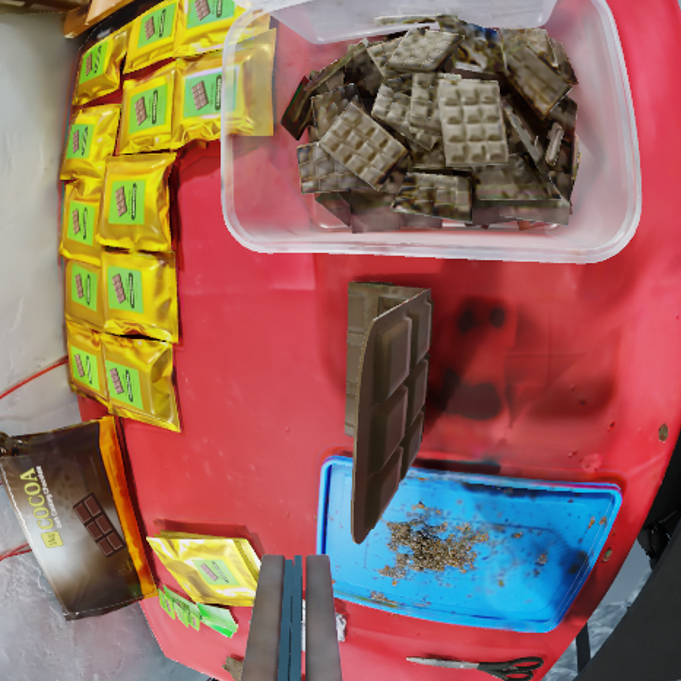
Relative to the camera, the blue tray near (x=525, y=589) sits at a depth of 26.1 cm.
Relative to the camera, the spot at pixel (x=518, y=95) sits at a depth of 17.0 cm.
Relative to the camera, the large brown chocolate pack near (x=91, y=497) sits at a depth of 35.3 cm.
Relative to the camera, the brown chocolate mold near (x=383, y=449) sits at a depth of 16.7 cm.
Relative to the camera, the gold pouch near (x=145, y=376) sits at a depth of 31.9 cm.
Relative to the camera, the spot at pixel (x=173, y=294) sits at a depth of 30.5 cm.
